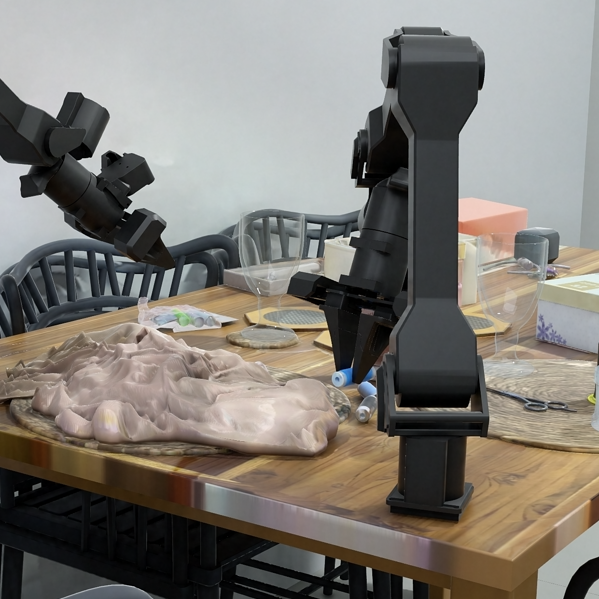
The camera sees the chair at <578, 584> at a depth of 1.33 metres.
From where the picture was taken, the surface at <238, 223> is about 2.39 metres away.
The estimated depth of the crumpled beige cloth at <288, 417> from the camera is 1.31 metres.
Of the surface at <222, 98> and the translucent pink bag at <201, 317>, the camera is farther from the surface at <222, 98>.
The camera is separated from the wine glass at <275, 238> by 1.70 metres.
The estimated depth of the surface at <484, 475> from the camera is 1.25 metres.
